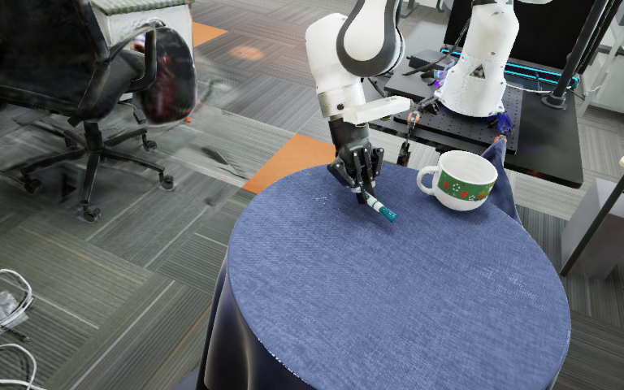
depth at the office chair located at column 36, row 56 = 5.2ft
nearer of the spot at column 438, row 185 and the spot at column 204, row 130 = The spot at column 438, row 185
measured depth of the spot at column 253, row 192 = 6.9ft
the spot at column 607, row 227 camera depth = 5.7ft
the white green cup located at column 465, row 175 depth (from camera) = 3.2ft
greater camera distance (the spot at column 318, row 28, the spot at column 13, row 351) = The spot at column 13, row 351
